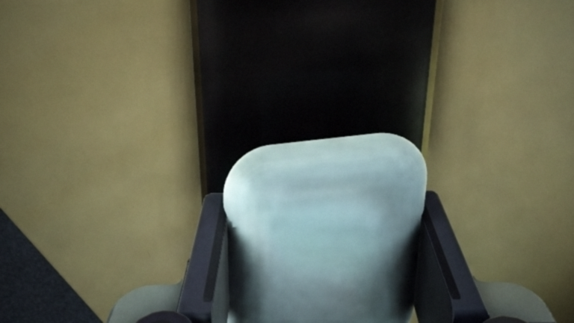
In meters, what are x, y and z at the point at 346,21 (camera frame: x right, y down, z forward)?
(0.018, -0.042, 0.146)

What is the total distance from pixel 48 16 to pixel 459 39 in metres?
0.133

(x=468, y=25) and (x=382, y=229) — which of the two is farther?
(x=468, y=25)

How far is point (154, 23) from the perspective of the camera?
157 mm

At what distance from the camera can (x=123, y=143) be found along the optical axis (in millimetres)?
171

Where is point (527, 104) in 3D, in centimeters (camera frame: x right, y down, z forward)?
(8.1, -1.9, 16.3)

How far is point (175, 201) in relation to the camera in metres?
0.178

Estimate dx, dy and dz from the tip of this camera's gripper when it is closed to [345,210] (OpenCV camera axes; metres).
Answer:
(0.004, -0.004, -0.023)

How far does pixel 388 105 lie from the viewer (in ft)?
0.507

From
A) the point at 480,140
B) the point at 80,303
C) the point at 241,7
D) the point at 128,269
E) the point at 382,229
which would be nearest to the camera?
the point at 382,229

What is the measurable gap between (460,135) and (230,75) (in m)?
0.081

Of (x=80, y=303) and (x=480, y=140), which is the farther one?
(x=80, y=303)

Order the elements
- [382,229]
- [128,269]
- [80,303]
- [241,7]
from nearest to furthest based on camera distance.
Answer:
1. [382,229]
2. [241,7]
3. [128,269]
4. [80,303]

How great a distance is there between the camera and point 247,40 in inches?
5.86

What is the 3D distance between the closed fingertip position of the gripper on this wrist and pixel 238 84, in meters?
0.054

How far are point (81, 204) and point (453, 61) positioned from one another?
5.54 inches

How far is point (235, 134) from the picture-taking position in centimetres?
15.9

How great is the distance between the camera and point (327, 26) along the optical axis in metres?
0.147

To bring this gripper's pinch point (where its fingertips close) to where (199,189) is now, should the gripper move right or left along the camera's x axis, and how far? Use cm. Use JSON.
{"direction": "left", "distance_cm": 4.0}

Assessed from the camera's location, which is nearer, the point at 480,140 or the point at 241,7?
the point at 241,7

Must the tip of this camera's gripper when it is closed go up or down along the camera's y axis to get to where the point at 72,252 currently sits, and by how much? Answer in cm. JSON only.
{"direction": "down", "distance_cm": 2.1}

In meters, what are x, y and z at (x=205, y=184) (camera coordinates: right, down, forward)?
(-0.028, 0.008, 0.165)

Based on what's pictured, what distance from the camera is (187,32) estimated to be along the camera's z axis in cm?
15.8

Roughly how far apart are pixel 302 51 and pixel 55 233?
11.6cm

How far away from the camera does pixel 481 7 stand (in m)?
0.153

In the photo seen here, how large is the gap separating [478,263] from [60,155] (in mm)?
159
